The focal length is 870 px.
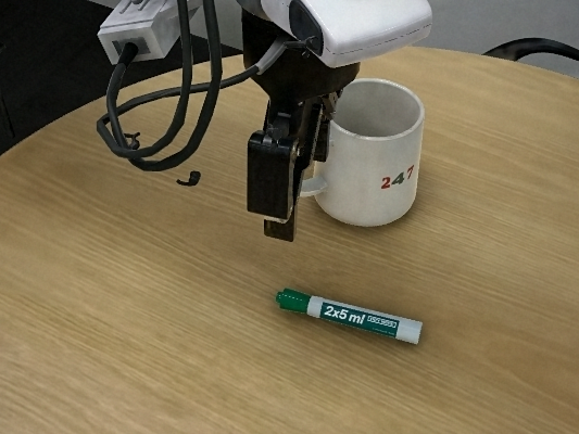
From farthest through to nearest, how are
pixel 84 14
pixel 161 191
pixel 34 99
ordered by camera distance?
pixel 84 14 → pixel 34 99 → pixel 161 191

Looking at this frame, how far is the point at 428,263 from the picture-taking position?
774 millimetres

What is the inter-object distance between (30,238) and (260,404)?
272mm

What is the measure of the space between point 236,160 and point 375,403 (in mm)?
303

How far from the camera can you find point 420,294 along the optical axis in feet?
2.454

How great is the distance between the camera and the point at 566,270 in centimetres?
77.2

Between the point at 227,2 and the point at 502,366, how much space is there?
1.499 meters

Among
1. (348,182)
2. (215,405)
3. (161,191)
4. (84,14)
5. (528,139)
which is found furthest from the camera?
(84,14)

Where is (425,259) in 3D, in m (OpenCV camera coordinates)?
(0.121, 0.038, 0.776)

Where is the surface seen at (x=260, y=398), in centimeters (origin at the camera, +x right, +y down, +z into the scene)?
(-2.3, 14.1, 67.0)

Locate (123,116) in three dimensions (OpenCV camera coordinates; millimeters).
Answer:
(-175, -106, 908)

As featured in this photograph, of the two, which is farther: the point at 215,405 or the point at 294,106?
the point at 215,405

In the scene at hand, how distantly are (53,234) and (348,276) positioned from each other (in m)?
0.270

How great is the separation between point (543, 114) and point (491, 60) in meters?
0.105

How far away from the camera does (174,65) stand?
220.6 centimetres

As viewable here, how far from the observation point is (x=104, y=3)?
222.1 centimetres

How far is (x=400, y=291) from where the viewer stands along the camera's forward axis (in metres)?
0.750

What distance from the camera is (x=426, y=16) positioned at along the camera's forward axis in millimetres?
460

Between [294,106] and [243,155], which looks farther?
[243,155]

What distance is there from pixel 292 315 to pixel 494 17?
1178mm

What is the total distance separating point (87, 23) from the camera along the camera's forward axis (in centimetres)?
229.3

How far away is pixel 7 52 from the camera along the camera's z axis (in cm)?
222.9

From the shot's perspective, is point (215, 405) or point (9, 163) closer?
point (215, 405)
